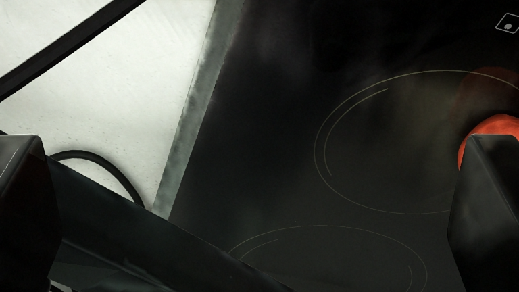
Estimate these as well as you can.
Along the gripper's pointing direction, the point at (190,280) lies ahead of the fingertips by 2.3 in.
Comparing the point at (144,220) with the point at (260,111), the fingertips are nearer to the point at (144,220).
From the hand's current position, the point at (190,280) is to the left.
